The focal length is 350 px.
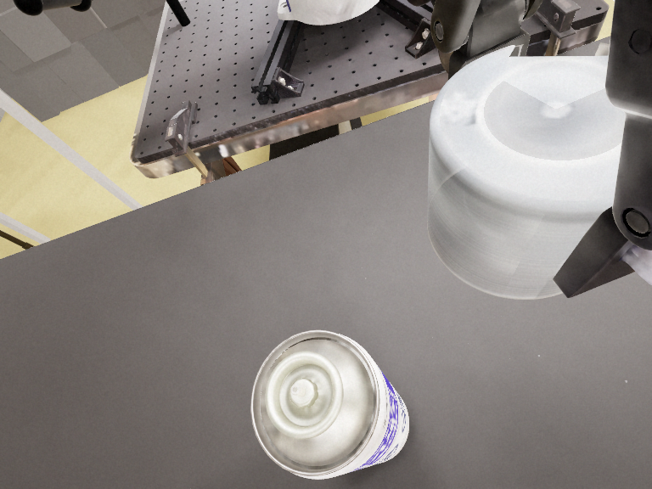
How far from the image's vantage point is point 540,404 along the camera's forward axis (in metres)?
0.27

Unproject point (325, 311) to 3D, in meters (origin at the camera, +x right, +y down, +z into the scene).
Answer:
(0.000, 0.066, 0.348)

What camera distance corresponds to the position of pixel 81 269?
47.1 cm

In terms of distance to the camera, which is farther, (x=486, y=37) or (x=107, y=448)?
(x=107, y=448)

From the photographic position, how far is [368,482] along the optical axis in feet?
0.89

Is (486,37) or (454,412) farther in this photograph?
(454,412)

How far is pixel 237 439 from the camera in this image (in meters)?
0.31

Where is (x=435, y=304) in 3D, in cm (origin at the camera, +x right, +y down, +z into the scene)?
(10.1, 5.5, 32.3)

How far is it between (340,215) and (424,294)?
13.1 centimetres

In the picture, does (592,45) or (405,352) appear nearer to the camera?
(405,352)

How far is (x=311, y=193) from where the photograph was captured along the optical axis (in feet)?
1.40

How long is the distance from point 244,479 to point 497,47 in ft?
1.11

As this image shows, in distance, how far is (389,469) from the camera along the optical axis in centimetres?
27.1

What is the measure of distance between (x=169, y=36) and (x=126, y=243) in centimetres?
46.4

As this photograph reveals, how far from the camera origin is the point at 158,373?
1.197 ft

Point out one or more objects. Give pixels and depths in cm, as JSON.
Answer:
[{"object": "aerosol can", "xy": [330, 401], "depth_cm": 14.1}, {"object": "translucent white lid", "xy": [520, 214], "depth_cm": 7.7}]

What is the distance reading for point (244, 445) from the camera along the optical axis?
30.8 centimetres

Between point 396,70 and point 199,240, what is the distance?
0.34 metres
